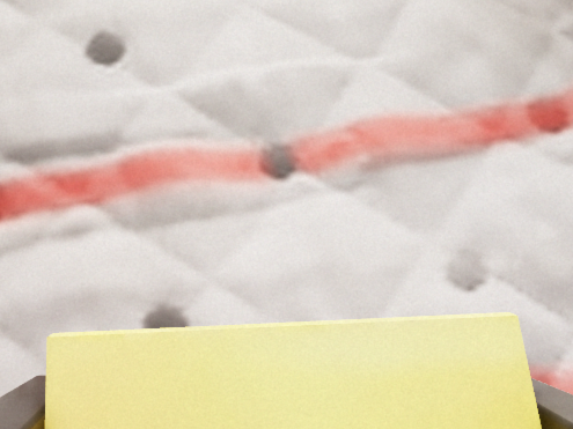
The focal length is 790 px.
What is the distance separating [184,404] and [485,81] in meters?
0.129

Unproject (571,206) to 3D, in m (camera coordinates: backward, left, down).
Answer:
(-0.181, -0.062, -0.001)

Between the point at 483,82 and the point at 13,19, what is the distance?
0.113 m

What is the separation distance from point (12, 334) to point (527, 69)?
13.3 centimetres

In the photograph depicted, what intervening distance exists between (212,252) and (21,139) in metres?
0.051

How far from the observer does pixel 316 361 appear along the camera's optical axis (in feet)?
0.315

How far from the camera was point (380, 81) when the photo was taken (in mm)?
190

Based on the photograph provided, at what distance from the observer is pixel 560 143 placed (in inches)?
7.40

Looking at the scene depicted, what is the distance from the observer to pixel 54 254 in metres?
0.162

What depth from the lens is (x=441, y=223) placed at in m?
0.176

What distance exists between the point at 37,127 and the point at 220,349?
0.100m

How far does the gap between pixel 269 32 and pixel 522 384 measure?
0.119m

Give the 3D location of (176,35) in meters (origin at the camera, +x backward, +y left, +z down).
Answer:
(-0.190, 0.027, -0.043)

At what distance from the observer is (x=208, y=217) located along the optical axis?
170 mm

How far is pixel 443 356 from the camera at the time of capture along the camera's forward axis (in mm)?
98

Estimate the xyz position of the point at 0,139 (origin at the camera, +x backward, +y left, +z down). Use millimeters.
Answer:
(-173, 64, -17)

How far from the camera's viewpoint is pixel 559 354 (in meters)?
0.166

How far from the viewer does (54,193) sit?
0.168 metres
